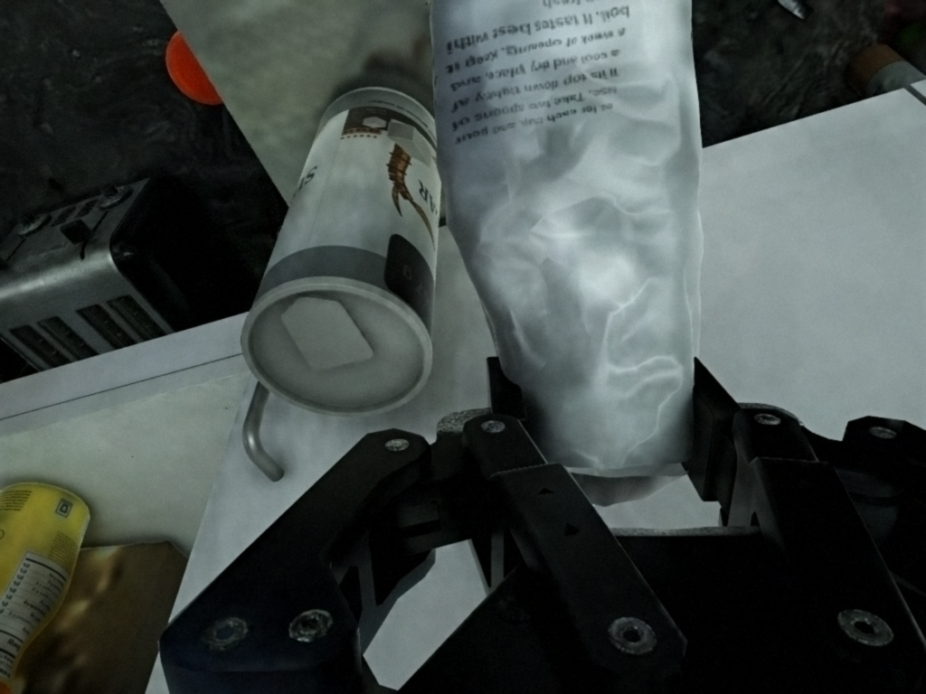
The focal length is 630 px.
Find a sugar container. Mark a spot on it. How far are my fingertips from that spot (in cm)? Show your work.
Where the fingertips would meet: at (586, 387), depth ≈ 17.0 cm
Sugar container: at (360, 260), depth ≈ 24.6 cm
Forward = object depth − fingertip depth = 24.6 − 17.0 = 7.6 cm
Right of the fingertips ≈ -7.3 cm
Down from the fingertips ≈ -4.5 cm
Distance = √(forward² + right² + down²) = √(7.6² + (-7.3)² + (-4.5)²) = 11.5 cm
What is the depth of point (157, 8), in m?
0.74
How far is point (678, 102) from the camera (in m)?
0.14
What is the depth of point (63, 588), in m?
0.48
